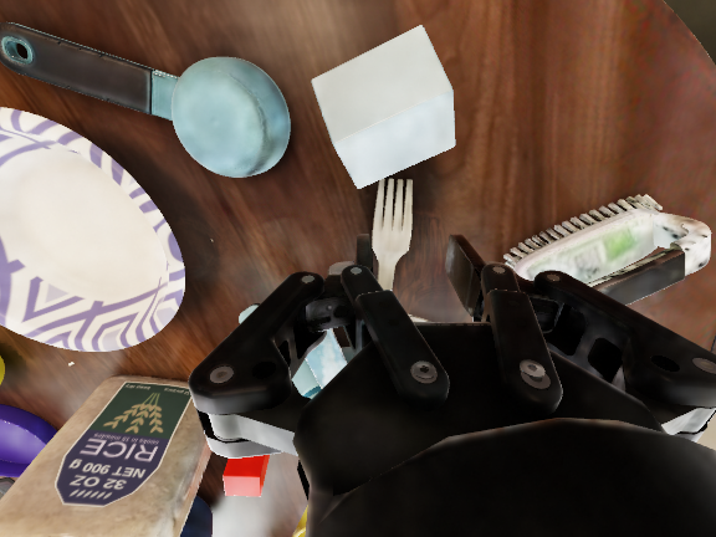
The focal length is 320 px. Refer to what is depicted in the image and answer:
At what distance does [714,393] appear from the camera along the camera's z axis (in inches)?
3.03

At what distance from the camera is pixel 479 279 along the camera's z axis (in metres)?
0.127

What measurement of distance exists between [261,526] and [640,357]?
495 millimetres

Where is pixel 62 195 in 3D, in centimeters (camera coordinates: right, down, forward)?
(-18.8, -4.6, 21.0)

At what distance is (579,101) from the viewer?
0.191 metres

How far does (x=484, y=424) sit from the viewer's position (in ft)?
0.225

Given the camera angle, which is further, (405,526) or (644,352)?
(644,352)

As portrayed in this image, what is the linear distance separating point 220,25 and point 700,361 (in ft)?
0.781

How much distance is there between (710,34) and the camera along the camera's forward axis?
2.566 ft

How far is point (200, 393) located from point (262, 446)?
23mm

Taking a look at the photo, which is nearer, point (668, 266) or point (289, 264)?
point (668, 266)

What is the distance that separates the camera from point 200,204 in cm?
21.6

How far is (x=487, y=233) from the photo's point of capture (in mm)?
231

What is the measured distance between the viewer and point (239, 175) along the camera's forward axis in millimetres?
186

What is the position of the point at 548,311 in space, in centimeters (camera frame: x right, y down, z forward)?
(7.2, 1.6, 12.0)

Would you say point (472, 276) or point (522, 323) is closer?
point (522, 323)

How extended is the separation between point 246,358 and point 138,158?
0.183m
